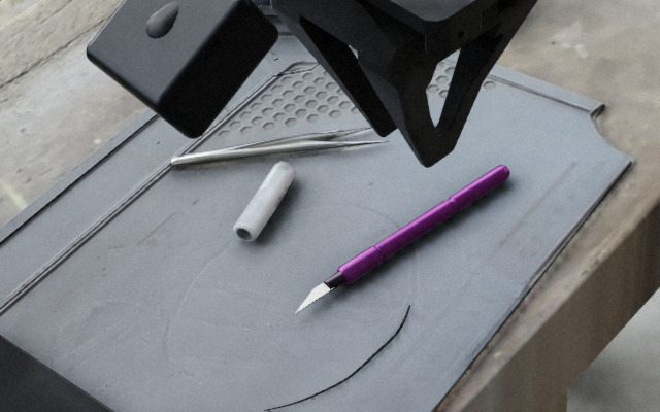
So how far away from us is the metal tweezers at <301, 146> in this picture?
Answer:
approximately 586mm
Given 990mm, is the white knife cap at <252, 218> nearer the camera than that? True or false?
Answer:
true
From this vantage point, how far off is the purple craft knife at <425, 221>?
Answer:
approximately 536mm
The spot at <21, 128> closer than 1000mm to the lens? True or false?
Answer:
true
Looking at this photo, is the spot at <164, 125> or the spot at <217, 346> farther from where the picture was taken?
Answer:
the spot at <164, 125>
